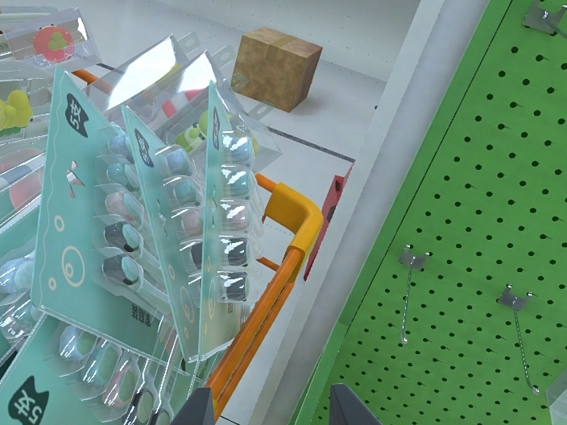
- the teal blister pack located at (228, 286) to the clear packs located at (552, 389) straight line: 609 mm
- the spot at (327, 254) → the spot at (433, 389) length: 249 mm
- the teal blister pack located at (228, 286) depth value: 251 mm
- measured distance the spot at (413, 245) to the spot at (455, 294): 86 mm
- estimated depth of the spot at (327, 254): 737 mm
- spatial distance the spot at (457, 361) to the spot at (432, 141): 314 mm
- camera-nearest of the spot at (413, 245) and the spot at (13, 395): The spot at (13, 395)
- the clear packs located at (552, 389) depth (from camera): 695 mm
